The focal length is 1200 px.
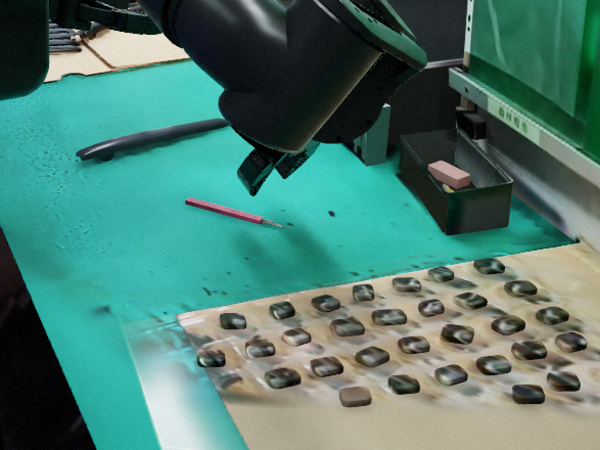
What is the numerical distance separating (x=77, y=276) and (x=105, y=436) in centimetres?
29.6

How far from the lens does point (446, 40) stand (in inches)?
71.35

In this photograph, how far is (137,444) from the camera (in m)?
1.095

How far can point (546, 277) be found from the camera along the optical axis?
4.453ft

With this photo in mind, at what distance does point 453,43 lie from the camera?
1800 mm

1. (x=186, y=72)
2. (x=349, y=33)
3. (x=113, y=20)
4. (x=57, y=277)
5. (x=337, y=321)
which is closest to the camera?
(x=349, y=33)

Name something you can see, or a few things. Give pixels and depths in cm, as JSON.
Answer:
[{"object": "black open box", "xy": [469, 203], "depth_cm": 143.5}, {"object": "pink pointed stick", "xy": [254, 217], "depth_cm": 147.4}, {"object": "small mottled rounded block", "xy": [303, 338], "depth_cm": 122.8}, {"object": "small dark rounded block", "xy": [531, 392], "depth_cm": 114.8}]

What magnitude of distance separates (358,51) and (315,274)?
52.0 cm

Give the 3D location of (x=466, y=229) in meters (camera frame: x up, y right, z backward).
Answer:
(-0.006, 0.201, -1.452)

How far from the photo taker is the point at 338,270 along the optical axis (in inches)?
54.13

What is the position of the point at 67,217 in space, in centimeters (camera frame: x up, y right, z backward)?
(0.9, -28.7, -148.4)

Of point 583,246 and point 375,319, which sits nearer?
point 375,319

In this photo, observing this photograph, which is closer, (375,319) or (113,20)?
(375,319)

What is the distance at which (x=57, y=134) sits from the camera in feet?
5.598

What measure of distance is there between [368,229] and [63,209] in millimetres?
383

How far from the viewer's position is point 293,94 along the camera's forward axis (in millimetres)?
887

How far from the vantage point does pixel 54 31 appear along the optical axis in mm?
2060

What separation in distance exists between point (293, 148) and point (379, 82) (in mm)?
113
